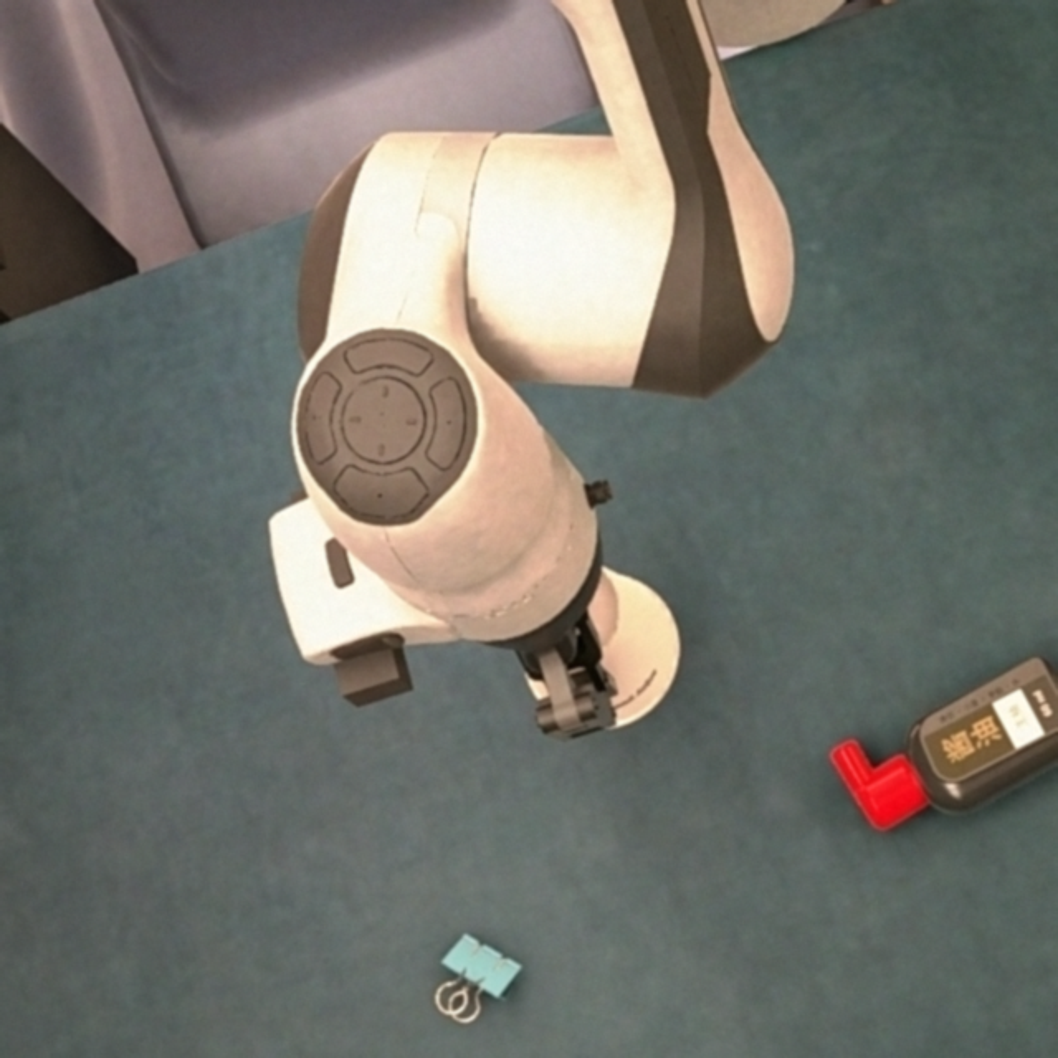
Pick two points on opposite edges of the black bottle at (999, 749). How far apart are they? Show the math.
Physical size ≈ 4.9 cm
Opposite edges: (968, 691), (1019, 786)
Size in the image = √((1019 − 968)² + (786 − 691)²) = 108 px
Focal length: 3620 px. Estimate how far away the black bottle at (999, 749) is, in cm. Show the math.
Distance from the camera = focal length × physical size / size in the image = 3620 × 4.9 / 108 = 164.2 cm
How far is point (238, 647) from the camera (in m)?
1.787
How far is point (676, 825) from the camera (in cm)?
171.5
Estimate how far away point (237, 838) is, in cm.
176.1
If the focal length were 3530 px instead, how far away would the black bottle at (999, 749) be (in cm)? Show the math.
Distance from the camera = focal length × physical size / size in the image = 3530 × 4.9 / 108 = 160.2 cm
